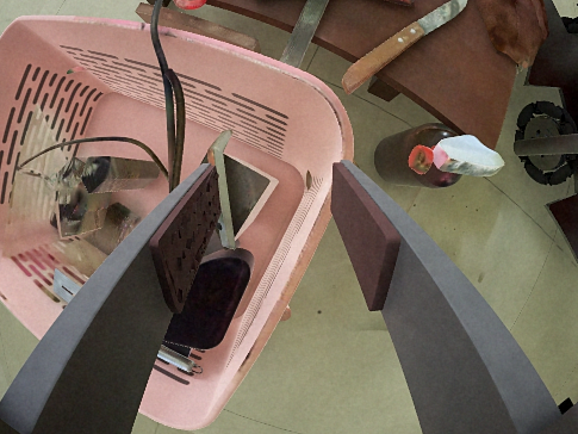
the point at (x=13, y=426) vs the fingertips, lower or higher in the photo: lower
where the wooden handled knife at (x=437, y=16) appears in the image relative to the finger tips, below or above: above
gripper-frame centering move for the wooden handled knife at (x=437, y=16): 17.7 centimetres to the right, then 14.7 centimetres up
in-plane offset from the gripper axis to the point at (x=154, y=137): 20.0 centimetres to the left, then 2.4 centimetres down
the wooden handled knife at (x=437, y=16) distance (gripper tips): 29.6 centimetres
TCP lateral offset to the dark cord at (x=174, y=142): 6.6 centimetres to the left
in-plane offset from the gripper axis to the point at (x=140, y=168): 19.1 centimetres to the left, then 5.5 centimetres down
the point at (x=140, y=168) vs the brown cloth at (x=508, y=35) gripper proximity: the point at (x=140, y=168)
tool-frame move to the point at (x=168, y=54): 9.0 centimetres to the left, then 7.5 centimetres up, then 13.0 centimetres forward
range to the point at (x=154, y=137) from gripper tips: 37.7 centimetres
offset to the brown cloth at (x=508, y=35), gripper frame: 28.6 centimetres to the right, then 15.7 centimetres up, then 17.7 centimetres forward
